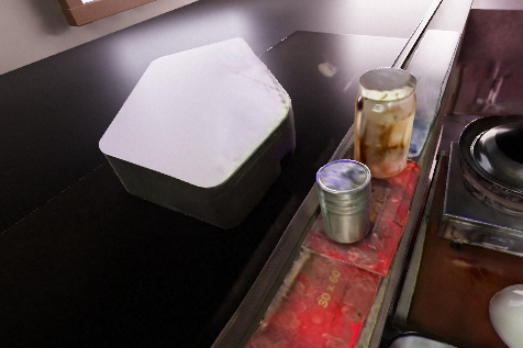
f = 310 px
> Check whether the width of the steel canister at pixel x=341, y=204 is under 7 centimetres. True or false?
true
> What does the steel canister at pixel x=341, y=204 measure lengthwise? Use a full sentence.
The longest measurement of the steel canister at pixel x=341, y=204 is around 8.6 centimetres.
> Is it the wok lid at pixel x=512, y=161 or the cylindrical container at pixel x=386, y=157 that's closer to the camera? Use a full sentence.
In the depth comparison of the wok lid at pixel x=512, y=161 and the cylindrical container at pixel x=386, y=157, the closer one is the cylindrical container.
